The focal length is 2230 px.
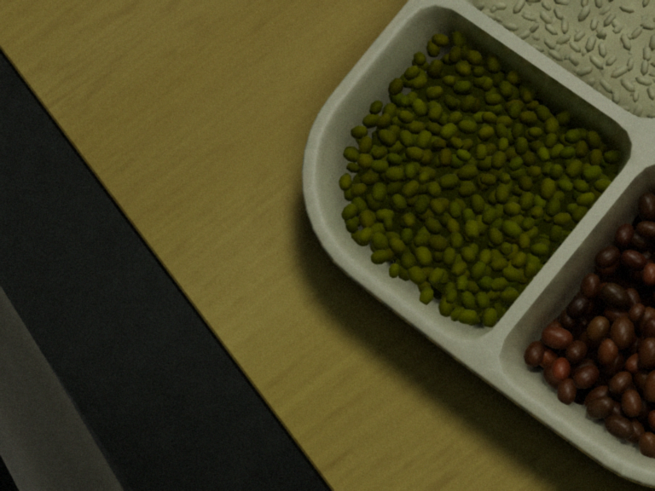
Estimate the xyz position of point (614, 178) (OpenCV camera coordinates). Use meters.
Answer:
(0.080, -0.019, 0.622)

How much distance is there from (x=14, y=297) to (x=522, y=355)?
86.6 cm

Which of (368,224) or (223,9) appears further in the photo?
(223,9)

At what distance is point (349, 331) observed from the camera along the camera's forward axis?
2.056ft

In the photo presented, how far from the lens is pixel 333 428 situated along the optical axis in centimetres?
61.8

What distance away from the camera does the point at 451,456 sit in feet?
2.005

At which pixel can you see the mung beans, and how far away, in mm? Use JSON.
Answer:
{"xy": [482, 184], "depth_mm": 618}

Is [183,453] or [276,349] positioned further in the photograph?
[183,453]

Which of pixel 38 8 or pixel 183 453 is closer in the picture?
pixel 38 8

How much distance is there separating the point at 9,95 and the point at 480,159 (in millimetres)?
903

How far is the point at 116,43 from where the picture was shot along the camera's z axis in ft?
2.182

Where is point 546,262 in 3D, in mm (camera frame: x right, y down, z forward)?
(61, 5, 617)

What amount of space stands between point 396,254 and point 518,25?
0.251ft

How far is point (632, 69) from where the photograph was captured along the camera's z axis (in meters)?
0.627

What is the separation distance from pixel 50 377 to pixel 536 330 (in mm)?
139

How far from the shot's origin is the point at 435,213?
24.26 inches

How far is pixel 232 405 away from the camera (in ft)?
4.570

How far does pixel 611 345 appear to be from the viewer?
1.969 ft
